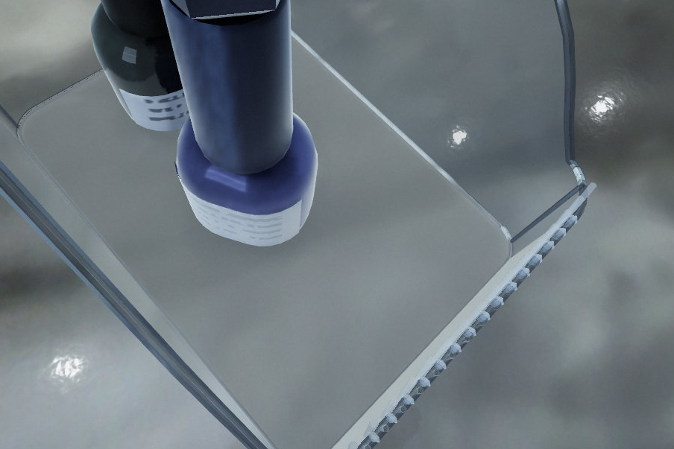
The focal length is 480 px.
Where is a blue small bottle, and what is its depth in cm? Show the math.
Pixel: (255, 213)
Edge pixels: (180, 182), (316, 178)
Apparent size = sqrt((316 - 180)^2 + (182 - 178)^2) = 136 px
Physical size: about 3.1 cm
Depth = focal length * physical size / apparent size = 480 * 3.1 / 136 = 10.9 cm
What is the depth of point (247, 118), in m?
0.084
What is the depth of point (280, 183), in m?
0.105
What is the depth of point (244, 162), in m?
0.097
